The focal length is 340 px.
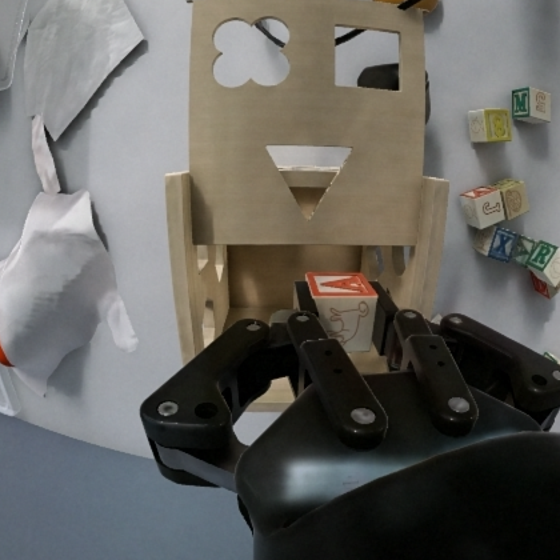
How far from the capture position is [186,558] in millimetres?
283

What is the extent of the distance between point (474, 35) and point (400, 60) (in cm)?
19.8

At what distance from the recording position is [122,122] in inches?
10.52

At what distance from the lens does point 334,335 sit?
154 millimetres

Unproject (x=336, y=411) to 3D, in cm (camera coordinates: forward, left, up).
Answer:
(7.5, -1.3, -3.0)

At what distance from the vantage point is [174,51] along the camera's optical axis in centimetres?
24.6

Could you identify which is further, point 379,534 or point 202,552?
point 202,552

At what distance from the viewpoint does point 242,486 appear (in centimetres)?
6.4

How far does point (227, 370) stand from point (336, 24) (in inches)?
6.54

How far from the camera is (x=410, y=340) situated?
0.105 m

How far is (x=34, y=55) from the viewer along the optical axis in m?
0.232

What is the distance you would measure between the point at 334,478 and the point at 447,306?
31.6 cm

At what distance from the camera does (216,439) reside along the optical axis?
76mm

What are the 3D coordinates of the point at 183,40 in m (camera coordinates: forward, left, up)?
(0.243, 0.086, 0.210)

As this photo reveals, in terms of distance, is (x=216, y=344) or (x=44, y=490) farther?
(x=44, y=490)

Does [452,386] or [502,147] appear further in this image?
[502,147]

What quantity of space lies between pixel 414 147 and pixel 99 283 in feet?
0.991
